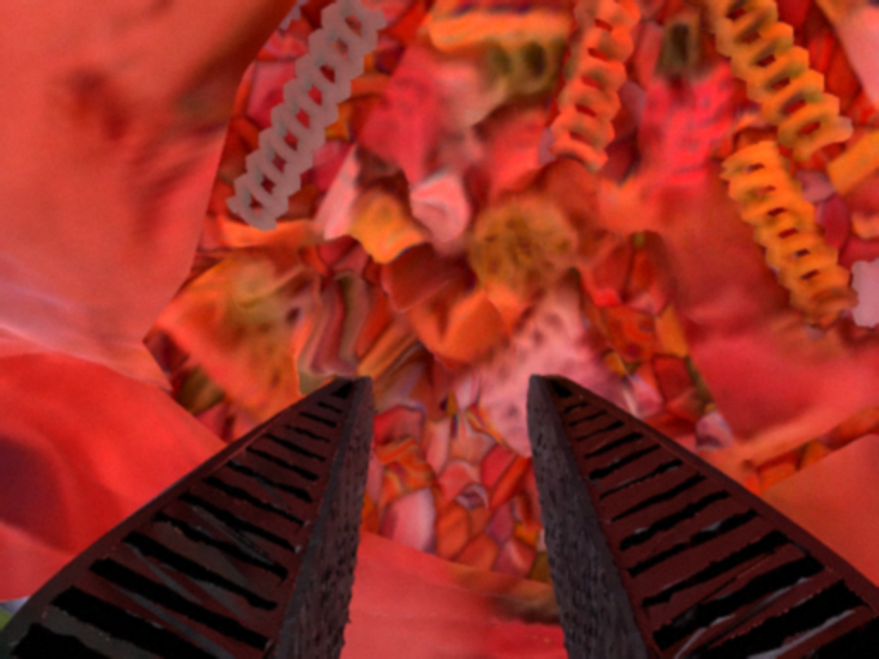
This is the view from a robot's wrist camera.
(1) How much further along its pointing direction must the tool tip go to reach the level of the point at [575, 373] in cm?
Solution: 3.7 centimeters
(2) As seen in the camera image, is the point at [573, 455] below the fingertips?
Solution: yes
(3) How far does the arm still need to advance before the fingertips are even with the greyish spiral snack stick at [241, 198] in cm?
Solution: 5.2 centimeters
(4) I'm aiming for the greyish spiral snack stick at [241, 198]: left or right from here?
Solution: left
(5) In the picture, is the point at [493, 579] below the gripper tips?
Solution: yes
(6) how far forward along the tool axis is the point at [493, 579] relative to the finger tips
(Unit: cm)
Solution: 0.7 centimeters
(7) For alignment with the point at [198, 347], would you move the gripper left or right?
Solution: left
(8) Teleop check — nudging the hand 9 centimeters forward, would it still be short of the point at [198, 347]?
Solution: no
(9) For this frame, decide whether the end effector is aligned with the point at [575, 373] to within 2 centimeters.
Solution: no
